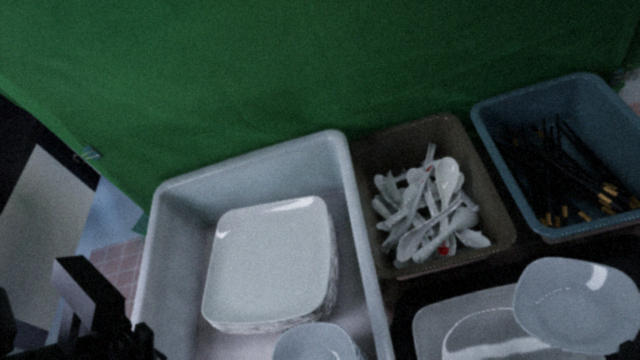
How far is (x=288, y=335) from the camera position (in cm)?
58.2

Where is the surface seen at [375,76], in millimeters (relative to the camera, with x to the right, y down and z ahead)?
(96, -179, 695)

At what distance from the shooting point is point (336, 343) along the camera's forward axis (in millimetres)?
570

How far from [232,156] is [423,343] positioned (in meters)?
0.490

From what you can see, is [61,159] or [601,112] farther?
[61,159]

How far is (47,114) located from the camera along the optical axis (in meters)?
0.681

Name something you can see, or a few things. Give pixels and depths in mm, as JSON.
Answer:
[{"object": "dish", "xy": [560, 314], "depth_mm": 494}, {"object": "white spoon", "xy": [464, 220], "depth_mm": 665}]

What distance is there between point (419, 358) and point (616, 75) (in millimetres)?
643

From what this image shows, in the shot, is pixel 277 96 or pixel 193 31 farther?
pixel 277 96

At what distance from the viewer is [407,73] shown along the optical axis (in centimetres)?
69.8

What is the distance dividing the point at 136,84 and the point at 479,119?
1.968ft

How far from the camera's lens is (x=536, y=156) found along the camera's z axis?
0.737 metres

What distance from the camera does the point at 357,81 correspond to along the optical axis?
699mm

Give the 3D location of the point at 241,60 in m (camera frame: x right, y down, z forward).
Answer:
(-0.124, -0.189, 0.635)

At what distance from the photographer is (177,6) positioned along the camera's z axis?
1.816 feet

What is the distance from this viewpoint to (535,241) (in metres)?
0.670

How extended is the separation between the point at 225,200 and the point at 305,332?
364 mm

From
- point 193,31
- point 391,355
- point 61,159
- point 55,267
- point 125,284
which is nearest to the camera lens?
point 55,267
